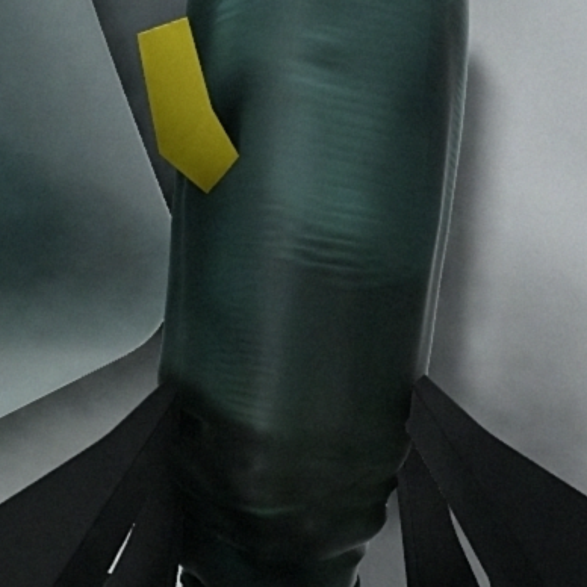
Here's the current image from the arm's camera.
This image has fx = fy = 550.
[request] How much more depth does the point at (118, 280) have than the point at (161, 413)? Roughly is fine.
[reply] approximately 4 cm
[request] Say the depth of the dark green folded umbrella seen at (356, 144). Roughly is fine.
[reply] approximately 9 cm
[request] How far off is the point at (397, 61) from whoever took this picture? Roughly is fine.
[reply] approximately 9 cm
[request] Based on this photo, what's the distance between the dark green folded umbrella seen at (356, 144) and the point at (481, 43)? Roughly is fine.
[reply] approximately 10 cm
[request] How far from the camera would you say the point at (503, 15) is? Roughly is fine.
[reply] approximately 16 cm
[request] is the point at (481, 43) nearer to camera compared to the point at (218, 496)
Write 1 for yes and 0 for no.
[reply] 0
